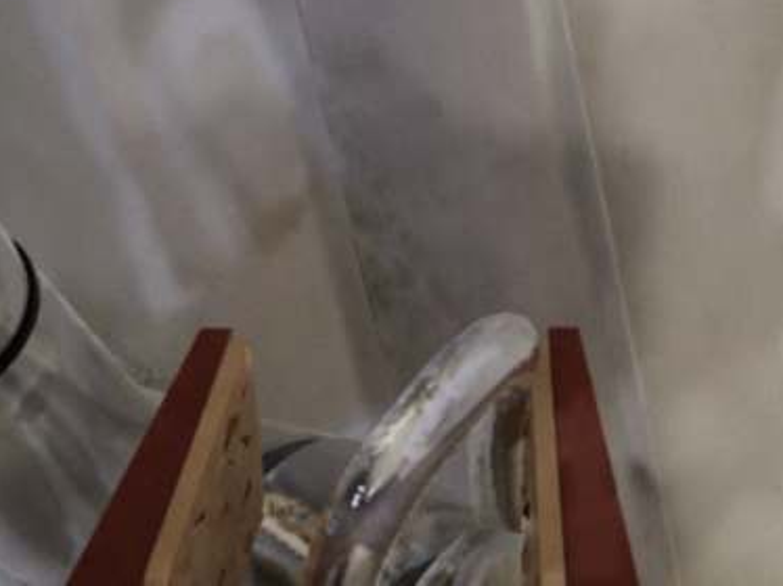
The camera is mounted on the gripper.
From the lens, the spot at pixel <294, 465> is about 19 cm away.
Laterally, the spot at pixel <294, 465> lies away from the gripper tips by 2 cm to the left.
